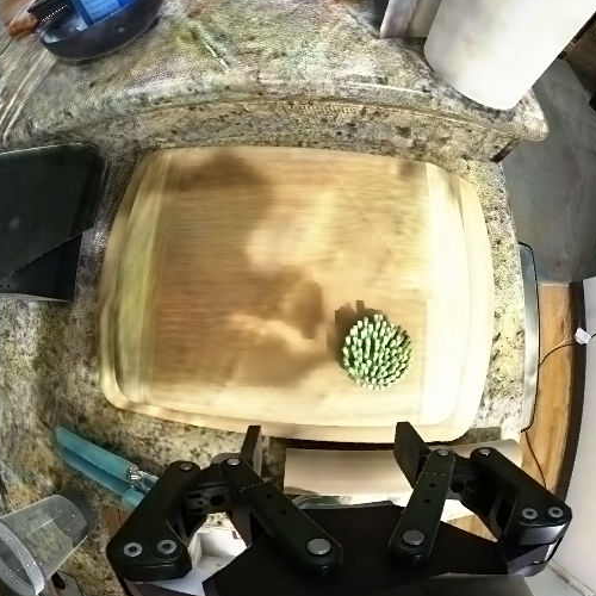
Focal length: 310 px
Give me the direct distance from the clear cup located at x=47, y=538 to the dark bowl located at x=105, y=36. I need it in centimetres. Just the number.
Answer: 55.3
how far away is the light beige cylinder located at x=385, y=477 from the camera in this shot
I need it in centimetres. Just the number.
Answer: 25.3
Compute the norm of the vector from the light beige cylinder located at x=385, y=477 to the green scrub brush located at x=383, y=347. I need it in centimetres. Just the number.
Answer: 13.2
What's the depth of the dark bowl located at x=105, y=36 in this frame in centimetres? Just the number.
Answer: 20.4
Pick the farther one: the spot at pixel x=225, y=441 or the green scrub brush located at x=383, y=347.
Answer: spot at pixel x=225, y=441
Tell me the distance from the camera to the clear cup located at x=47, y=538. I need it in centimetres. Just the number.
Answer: 18.2
